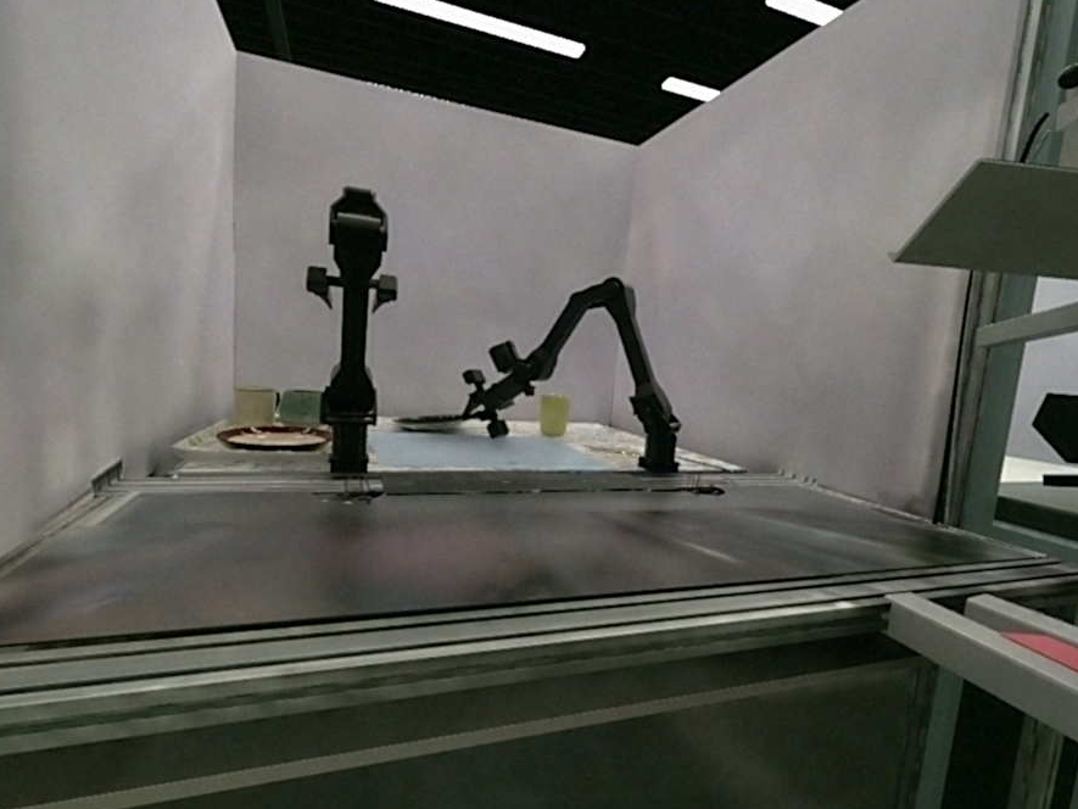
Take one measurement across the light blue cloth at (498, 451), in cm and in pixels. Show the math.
Physical size ≈ 46.6 cm
Edge pixels: (372, 448), (584, 454)
Size in pixels = sqrt((584 - 372)^2 + (454 - 448)^2) = 212 px
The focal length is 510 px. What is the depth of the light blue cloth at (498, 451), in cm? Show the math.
Distance = focal length * physical size / size in pixels = 510 * 46.6 / 212 = 112.1 cm
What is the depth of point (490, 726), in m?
0.397
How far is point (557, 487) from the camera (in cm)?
84.9
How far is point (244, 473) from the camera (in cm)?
80.3
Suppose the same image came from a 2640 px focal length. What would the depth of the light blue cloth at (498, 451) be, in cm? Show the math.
Distance = focal length * physical size / size in pixels = 2640 * 46.6 / 212 = 580.3 cm
